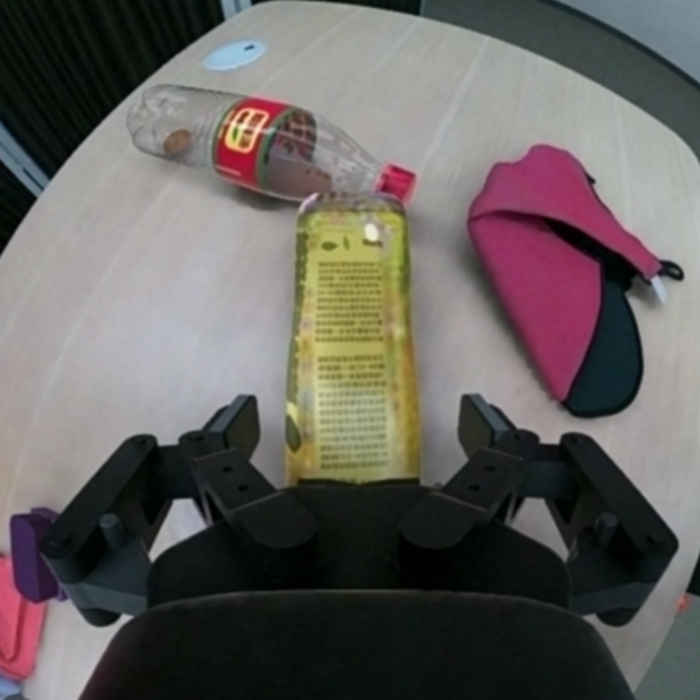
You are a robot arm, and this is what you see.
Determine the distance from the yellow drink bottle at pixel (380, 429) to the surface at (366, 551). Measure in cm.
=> Looks like 7.8 cm.
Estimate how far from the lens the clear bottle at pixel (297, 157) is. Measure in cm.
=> The clear bottle at pixel (297, 157) sits about 18.4 cm away.
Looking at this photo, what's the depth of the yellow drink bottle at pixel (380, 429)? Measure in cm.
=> It's 13.9 cm away.
